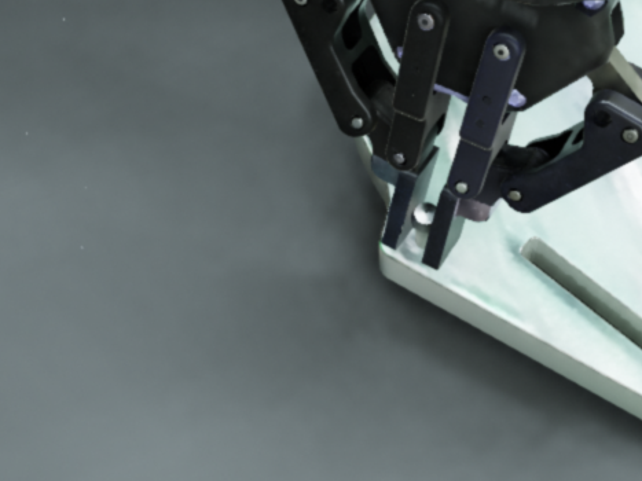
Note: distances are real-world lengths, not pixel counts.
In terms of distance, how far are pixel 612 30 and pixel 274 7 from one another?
214mm

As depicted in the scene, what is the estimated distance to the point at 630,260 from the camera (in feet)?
1.477

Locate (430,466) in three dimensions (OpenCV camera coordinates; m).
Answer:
(0.040, 0.083, 0.443)

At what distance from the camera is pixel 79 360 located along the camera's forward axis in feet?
1.538

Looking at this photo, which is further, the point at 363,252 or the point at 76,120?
the point at 76,120

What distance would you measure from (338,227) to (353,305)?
3.5 cm

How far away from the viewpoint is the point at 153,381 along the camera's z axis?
1.520ft

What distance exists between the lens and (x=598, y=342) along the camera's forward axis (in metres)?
0.436

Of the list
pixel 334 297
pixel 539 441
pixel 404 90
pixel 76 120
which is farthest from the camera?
pixel 76 120

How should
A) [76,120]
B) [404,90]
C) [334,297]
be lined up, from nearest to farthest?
[404,90], [334,297], [76,120]

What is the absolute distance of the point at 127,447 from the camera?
1.484ft

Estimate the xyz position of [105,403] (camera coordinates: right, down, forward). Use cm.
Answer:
(-8.2, 6.2, 46.0)

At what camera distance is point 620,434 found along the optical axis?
1.456 ft

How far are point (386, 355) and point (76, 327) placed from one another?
12.2 centimetres

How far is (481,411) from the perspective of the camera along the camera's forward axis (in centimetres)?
45.1

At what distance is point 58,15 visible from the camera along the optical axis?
1.778 feet

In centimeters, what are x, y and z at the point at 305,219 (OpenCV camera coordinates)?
(-0.6, -0.9, 49.0)

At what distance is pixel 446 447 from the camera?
44.5 cm

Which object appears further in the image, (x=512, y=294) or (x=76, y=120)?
(x=76, y=120)

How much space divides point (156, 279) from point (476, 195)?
0.469 feet

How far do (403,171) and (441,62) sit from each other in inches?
1.83

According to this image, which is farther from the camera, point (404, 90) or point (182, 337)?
point (182, 337)

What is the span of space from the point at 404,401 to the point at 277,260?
0.077 meters
